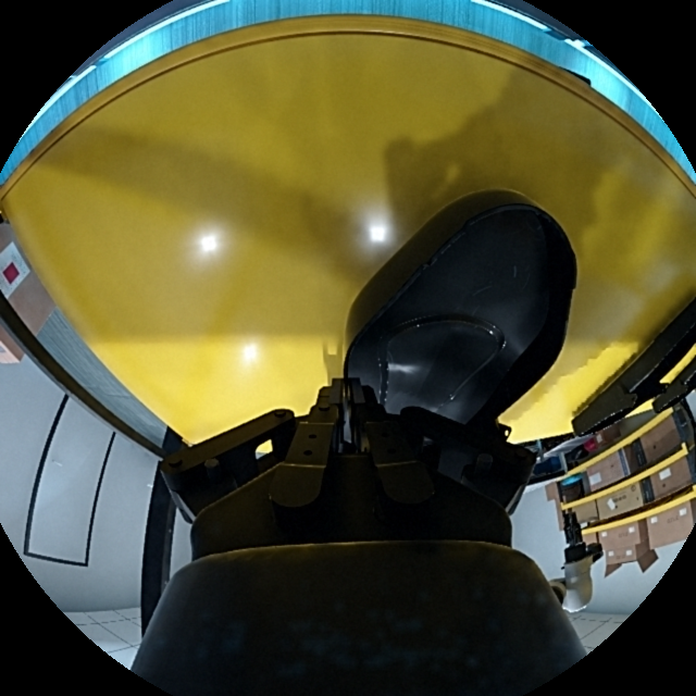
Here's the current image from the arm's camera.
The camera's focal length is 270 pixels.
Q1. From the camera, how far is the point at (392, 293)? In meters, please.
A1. Looks like 0.099 m.

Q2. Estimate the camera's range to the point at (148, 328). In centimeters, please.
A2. Depth: 18.6 cm.

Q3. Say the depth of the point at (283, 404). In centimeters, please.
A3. Close to 27.8 cm.

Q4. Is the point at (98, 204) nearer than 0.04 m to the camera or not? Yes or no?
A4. No

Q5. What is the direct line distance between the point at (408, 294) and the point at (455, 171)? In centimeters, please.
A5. The distance is about 6.7 cm.

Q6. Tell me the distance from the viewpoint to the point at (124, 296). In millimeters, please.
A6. It's about 156 mm away.

